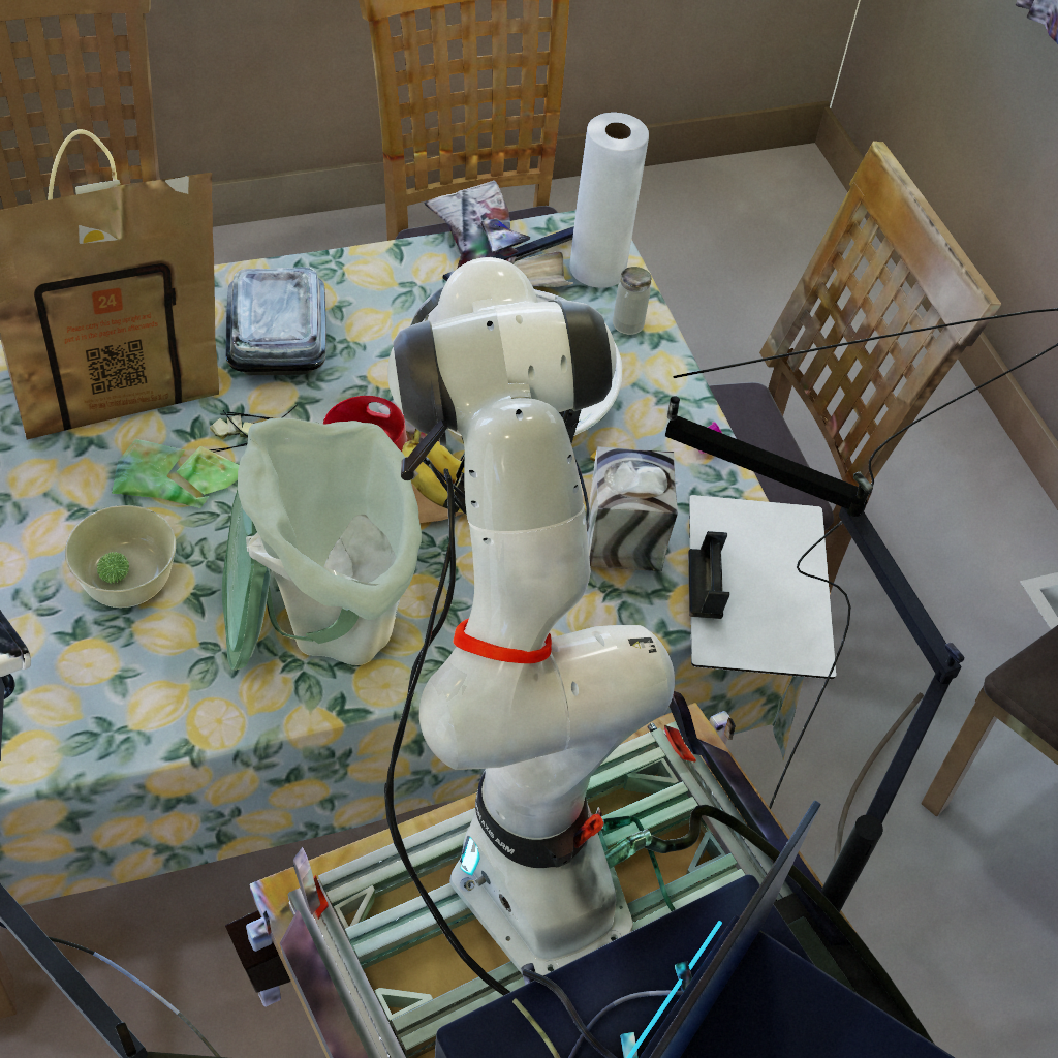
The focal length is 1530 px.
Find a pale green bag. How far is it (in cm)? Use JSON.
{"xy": [306, 503], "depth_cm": 204.4}
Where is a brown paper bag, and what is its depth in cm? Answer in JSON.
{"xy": [92, 257], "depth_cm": 208.7}
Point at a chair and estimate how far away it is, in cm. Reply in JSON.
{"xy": [947, 276], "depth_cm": 235.8}
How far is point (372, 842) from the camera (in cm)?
180.8
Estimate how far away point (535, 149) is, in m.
3.05
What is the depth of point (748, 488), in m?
2.28
